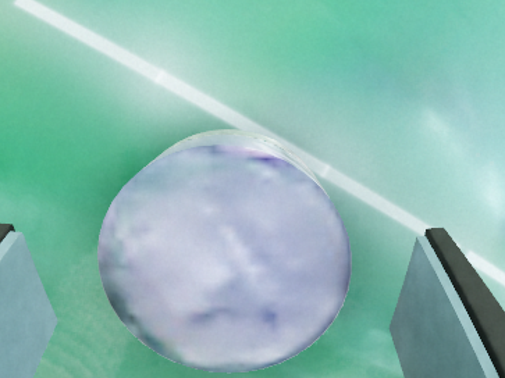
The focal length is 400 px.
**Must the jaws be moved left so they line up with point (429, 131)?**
No

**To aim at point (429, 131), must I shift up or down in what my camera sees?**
Up

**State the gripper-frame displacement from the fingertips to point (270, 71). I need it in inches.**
0.5 in to the right / 1.3 in up / 2.2 in forward

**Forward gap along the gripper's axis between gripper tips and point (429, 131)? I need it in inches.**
Approx. 2.0 in

